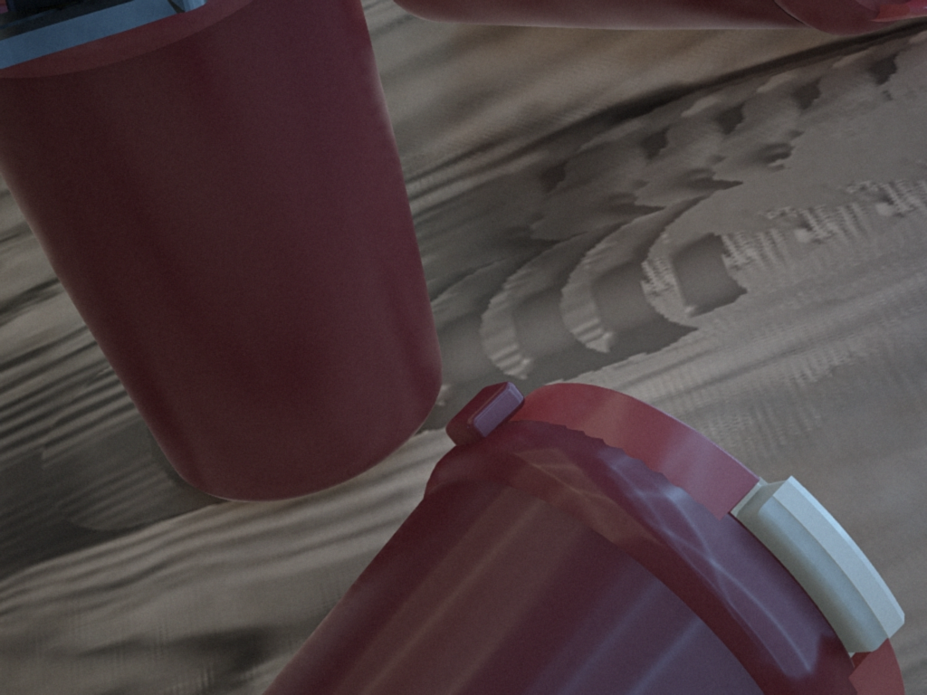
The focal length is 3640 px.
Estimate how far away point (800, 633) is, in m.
0.56
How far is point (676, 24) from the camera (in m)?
0.83
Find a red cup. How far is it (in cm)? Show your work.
Location: (310, 369)
Opposite edges: (71, 300), (411, 214)
Apparent size = √((411 − 71)² + (300 − 214)²) = 351 px
Physical size ≈ 7.0 cm
Distance from the camera = focal length × physical size / apparent size = 3640 × 7.0 / 351 = 72.6 cm
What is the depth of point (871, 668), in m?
0.57
